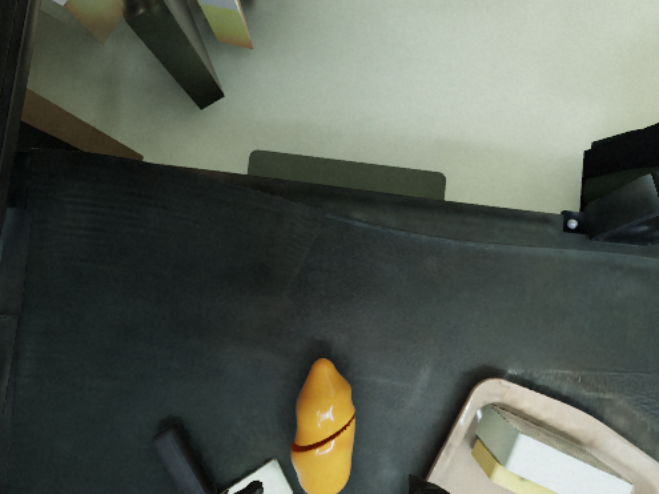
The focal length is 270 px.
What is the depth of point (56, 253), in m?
0.180
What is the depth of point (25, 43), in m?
0.181
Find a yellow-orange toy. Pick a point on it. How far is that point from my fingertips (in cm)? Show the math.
Where the fingertips would meet: at (335, 486), depth ≈ 11.4 cm
Yellow-orange toy: at (318, 424), depth ≈ 14.8 cm
Forward = object depth - fingertip depth = 14.8 - 11.4 = 3.4 cm
Right of the fingertips ≈ -1.1 cm
Down from the fingertips ≈ -0.6 cm
Straight-line distance = √(forward² + right² + down²) = √(3.4² + (-1.1)² + (-0.6)²) = 3.6 cm
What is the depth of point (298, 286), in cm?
18.5
